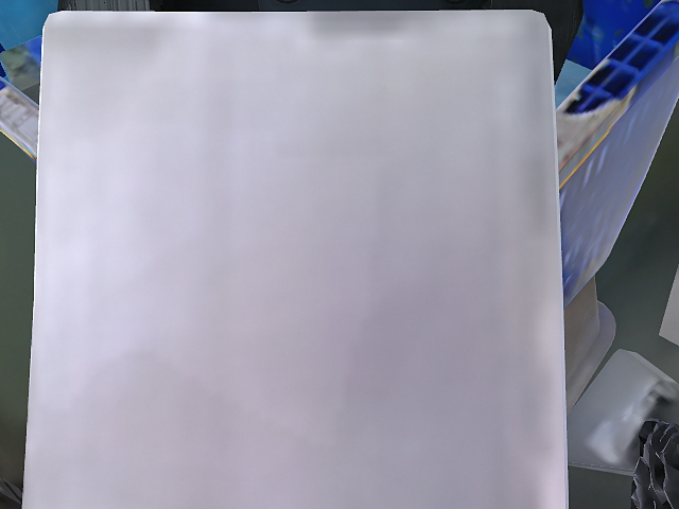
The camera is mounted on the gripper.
<question>Report the depth value at the spot at pixel (508, 91). I need it in centimeters.</question>
<answer>Around 9.0 cm</answer>
<question>Please estimate how far the spot at pixel (111, 269) lies ahead of the gripper tips along its pointing axis. I need it in centimeters.</question>
<answer>Around 0.7 cm</answer>
<question>How far forward must the end effector still travel before its fingertips draw even with the spot at pixel (214, 59) in centimeters?</question>
<answer>Around 2.4 cm</answer>
<question>which way to nudge the arm for the spot at pixel (508, 91), left or right</question>
<answer>Right</answer>
<question>Please check if the fingers are aligned to the spot at pixel (214, 59) within 2 cm. Reply YES or NO.</question>
<answer>NO</answer>
